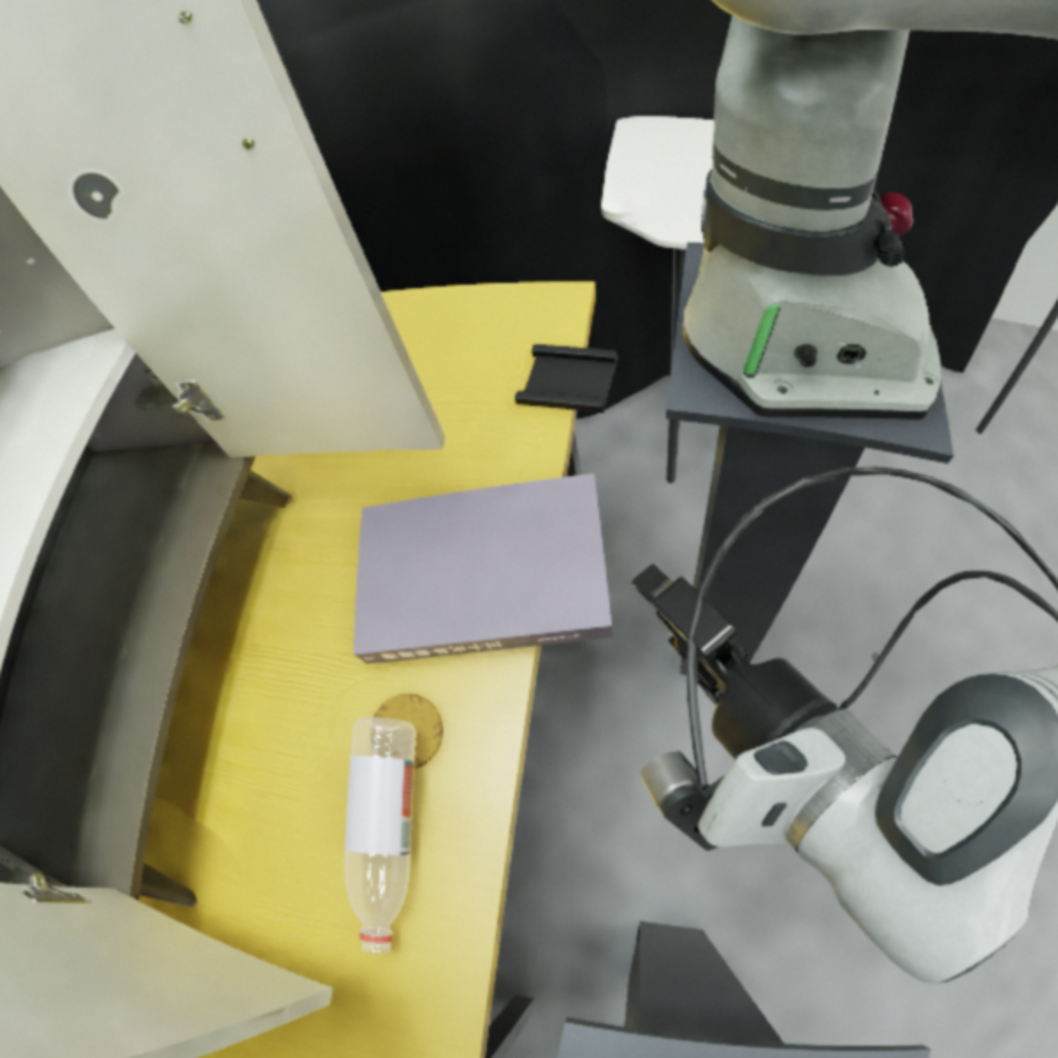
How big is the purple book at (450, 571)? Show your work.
Real span ≈ 26.0 cm
Edges: (357, 582), (604, 555)
Span in the image = √((604 − 357)² + (582 − 555)²) = 248 px
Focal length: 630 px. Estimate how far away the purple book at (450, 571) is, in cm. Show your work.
Depth = focal length × real span / span in the image = 630 × 26.0 / 248 = 66.0 cm
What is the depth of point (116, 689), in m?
0.518
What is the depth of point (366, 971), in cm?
53.0
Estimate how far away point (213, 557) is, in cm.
56.5
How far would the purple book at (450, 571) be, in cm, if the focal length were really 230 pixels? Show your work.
Depth = focal length × real span / span in the image = 230 × 26.0 / 248 = 24.1 cm
